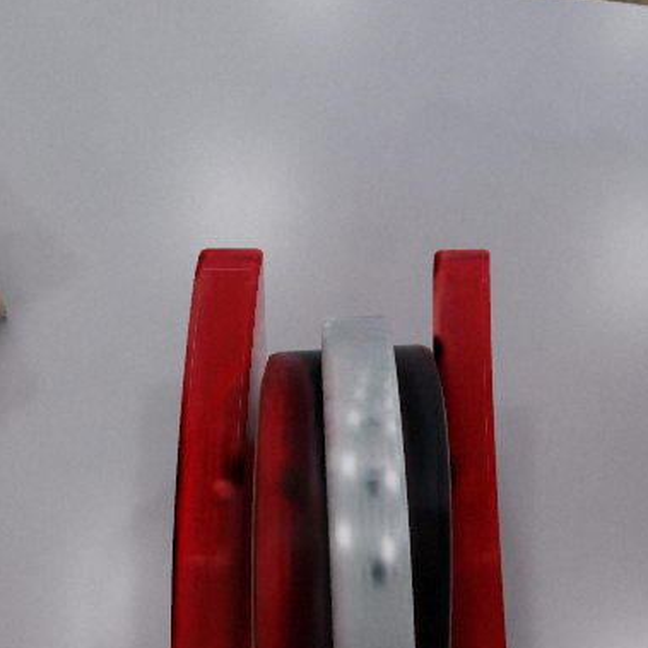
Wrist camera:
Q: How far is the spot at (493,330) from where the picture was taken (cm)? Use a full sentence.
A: From where the picture was taken, the spot at (493,330) is about 32.4 cm away.
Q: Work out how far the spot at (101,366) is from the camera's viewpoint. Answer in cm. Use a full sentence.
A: The z-distance from the camera to the spot at (101,366) is 31.7 cm.
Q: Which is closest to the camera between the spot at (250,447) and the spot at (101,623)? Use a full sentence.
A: Measured from the camera, the closer of the spot at (250,447) and the spot at (101,623) is the spot at (250,447).
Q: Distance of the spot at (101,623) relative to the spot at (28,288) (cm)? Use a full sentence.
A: The 3D distance between the spot at (28,288) and the spot at (101,623) comes to 10.1 cm.
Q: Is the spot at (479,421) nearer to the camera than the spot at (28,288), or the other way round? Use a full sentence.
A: Depth-wise, of the spot at (28,288) and the spot at (479,421), the nearer is the spot at (479,421).
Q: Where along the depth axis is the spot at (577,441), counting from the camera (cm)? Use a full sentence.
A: The camera is separated from the spot at (577,441) by 30.6 cm.
